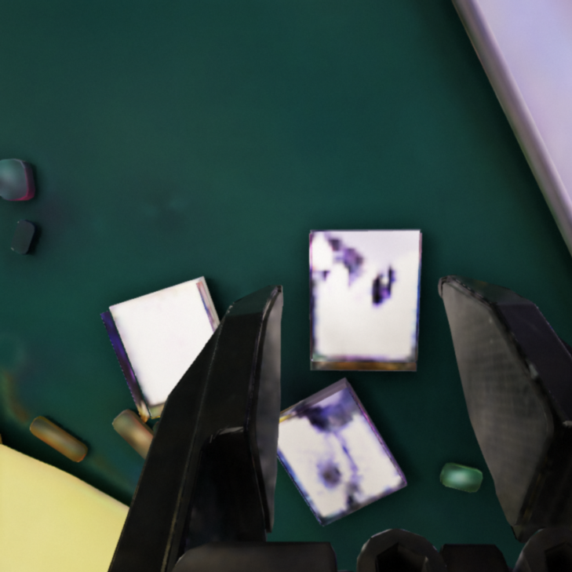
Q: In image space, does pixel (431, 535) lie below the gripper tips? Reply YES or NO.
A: YES
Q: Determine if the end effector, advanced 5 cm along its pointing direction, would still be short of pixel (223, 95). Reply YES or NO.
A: NO
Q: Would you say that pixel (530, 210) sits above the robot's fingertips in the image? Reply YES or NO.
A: YES
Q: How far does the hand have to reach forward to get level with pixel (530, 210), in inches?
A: 0.7
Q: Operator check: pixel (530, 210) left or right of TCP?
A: right
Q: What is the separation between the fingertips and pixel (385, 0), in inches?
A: 2.7
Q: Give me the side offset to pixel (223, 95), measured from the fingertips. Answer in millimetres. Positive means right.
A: -34
